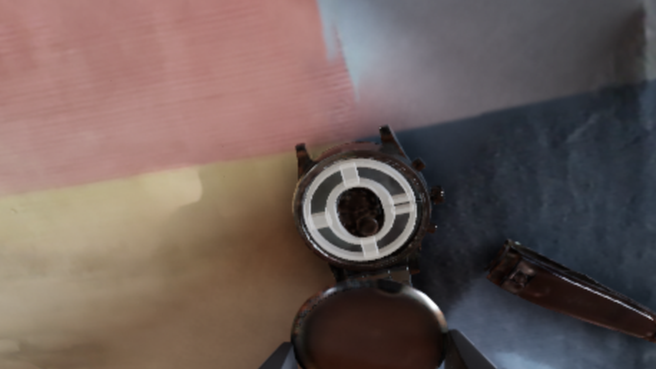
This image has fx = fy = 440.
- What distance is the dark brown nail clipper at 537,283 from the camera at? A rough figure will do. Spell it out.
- fourteen centimetres
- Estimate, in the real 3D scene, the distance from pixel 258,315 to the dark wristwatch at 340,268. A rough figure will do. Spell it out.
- four centimetres
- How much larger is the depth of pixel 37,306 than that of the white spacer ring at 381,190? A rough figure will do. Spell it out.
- five centimetres
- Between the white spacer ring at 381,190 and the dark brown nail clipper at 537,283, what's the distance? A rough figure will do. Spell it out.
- six centimetres
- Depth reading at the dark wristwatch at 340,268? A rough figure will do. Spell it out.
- fifteen centimetres
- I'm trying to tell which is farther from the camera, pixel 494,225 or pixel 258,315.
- pixel 258,315
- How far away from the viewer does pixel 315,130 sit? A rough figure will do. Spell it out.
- fourteen centimetres
